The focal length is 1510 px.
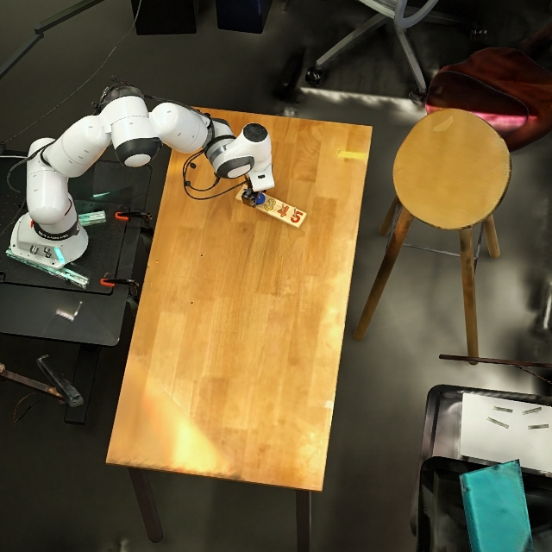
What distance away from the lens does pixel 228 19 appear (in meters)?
5.74

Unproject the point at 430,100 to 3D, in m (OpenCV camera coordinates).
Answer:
(0.559, -0.634, 5.451)

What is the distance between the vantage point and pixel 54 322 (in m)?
4.34

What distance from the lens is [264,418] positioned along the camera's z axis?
4.19 meters

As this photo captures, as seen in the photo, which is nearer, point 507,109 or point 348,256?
point 348,256

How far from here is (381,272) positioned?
4.84 metres

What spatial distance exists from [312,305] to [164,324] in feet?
1.41

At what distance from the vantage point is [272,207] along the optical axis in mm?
4501

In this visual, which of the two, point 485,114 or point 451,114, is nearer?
point 451,114

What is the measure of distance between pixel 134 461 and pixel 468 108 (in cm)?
199.6

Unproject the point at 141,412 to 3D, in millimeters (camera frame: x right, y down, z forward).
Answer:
(-374, 381, 4207)

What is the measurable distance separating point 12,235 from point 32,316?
0.25 meters

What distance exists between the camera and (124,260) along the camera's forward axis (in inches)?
174.68

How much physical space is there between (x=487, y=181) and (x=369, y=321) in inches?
30.12

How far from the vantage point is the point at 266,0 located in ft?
18.82

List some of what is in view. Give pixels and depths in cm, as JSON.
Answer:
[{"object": "stool", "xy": [466, 155], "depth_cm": 455.7}]

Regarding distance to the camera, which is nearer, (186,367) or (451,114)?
(186,367)

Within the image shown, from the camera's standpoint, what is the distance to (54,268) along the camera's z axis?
14.314 feet
